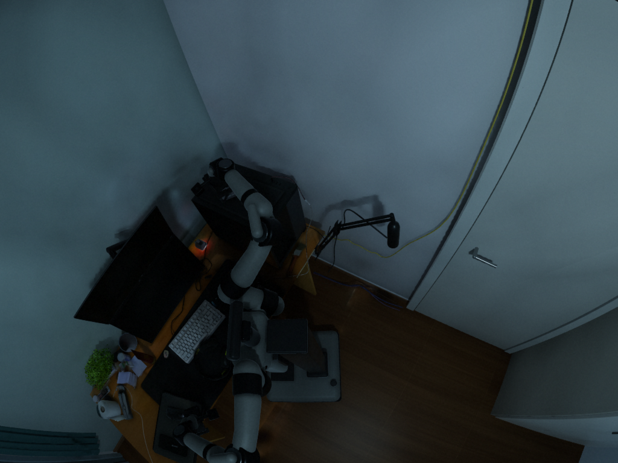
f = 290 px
(1) Is the black headphones located at (209, 343) more in the foreground than the surface at (376, 346)?
Solution: yes
(2) Determine the distance from the surface at (376, 346) to the green plant located at (102, 375). Answer in feet. Reply in plain English.
Solution: Somewhere around 5.7 ft.
(3) distance camera the white keyboard located at (205, 319)
Answer in feet. Reply in plain English.
Solution: It's about 4.5 ft away.
(4) Depth estimate for the computer case located at (293, 226), please. Answer in feet. Reply in plain English.
Solution: It's about 4.8 ft away.
(5) What's the z-distance of the green plant located at (102, 375) from the camera, in feet? Reply in plain English.
Solution: It's about 3.7 ft away.
